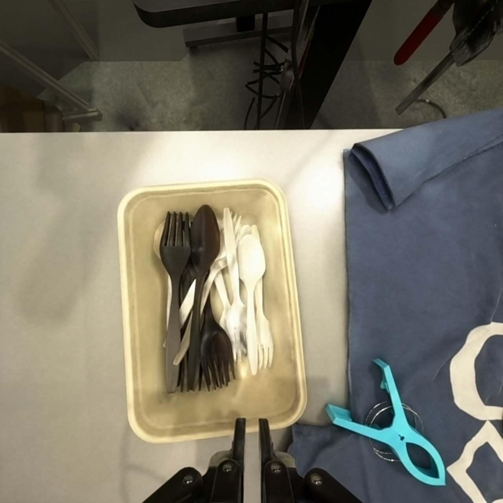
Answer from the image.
Question: The gripper needs to line up with the white plastic fork at pixel (234,320); what side-to-side move does that take, in cm? A rough figure will do.
Answer: 2 cm left.

Question: What's the camera's distance to the black plastic fork at pixel (173,256)?
[1] 21 cm [2] 11 cm [3] 6 cm [4] 39 cm
Answer: [1] 21 cm

Question: State the distance between the gripper fingertips and the white plastic spoon at pixel (245,252).
[1] 15 cm [2] 21 cm
Answer: [1] 15 cm

Question: In the approach direction, what's the distance between the fingertips and the dark plastic utensil at pixel (200,256)?
[1] 6 cm [2] 13 cm
Answer: [1] 6 cm

Question: Is the turquoise peg at pixel (395,427) less than 30 cm from where the fingers end?
[1] No [2] Yes
Answer: [2] Yes

Question: With depth held fixed, what translation aligns the gripper with the dark plastic utensil at pixel (200,256)?
[1] 5 cm left and 13 cm up [2] 5 cm right and 13 cm down [3] 5 cm left and 13 cm down [4] 5 cm right and 13 cm up
Answer: [1] 5 cm left and 13 cm up

Question: To aim at the black plastic fork at pixel (173,256), where should the TCP go, across and up or down?
[1] 8 cm right and 13 cm down [2] 8 cm right and 13 cm up [3] 8 cm left and 13 cm up [4] 8 cm left and 13 cm down
Answer: [3] 8 cm left and 13 cm up

Question: How far apart are the jaw tips and the point at (188,284)?
[1] 9 cm [2] 14 cm
Answer: [2] 14 cm

